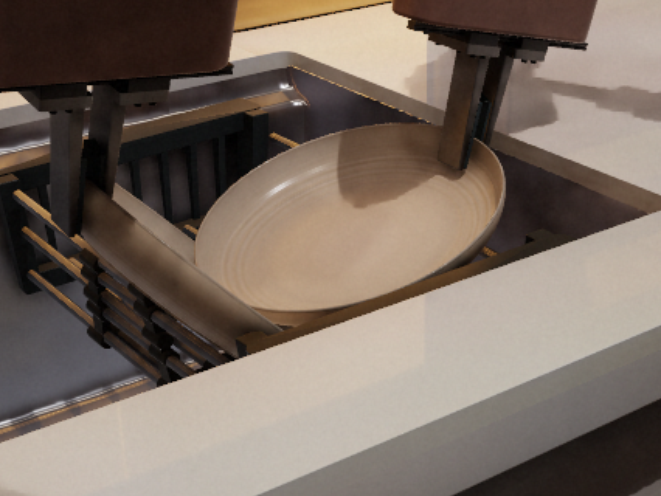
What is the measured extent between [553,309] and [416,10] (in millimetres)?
216

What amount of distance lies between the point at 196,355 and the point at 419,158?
7.59 inches

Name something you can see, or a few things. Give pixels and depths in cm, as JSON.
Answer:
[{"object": "beige plate", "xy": [166, 270], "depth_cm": 60.7}]

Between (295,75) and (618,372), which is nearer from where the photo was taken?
(618,372)

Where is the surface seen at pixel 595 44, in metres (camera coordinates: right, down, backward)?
(0.210, -0.162, -0.990)

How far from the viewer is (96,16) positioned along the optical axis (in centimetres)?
56.5

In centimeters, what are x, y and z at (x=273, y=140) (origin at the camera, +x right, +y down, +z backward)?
(-4.3, -8.1, -94.2)

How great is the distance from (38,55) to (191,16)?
3.08 inches

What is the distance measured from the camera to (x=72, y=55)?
1.862 ft

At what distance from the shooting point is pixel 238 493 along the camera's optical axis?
454 millimetres

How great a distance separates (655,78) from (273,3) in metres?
0.378

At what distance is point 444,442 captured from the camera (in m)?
0.504

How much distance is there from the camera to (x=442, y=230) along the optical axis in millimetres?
748

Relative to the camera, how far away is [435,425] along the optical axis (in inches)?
19.59

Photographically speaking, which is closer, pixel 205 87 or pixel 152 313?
pixel 152 313

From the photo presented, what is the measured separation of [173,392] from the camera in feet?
1.705

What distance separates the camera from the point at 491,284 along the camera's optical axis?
0.606 metres

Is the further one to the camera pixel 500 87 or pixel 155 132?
pixel 155 132
